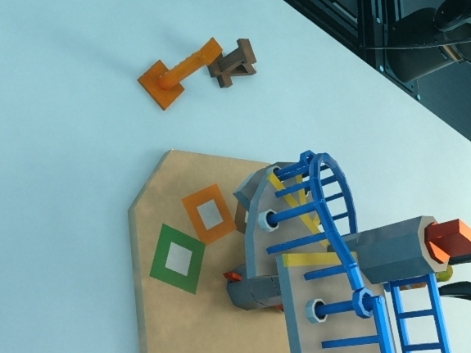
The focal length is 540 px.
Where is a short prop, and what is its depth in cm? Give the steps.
Pixel: (235, 65)
Edge pixels: (209, 74), (253, 52)
Apparent size = sqrt((253 - 209)^2 + (74 - 52)^2) = 49 px
True size: about 5.1 cm
Depth = focal length * true size / apparent size = 540 * 5.1 / 49 = 56.2 cm
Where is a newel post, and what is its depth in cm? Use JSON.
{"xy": [400, 246], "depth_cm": 36.0}
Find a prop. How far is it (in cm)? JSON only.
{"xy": [159, 81], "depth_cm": 49.3}
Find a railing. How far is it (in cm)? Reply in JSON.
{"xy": [273, 219], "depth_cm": 36.0}
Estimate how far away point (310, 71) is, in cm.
68.9
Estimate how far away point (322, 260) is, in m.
0.355
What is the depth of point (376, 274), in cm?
37.7
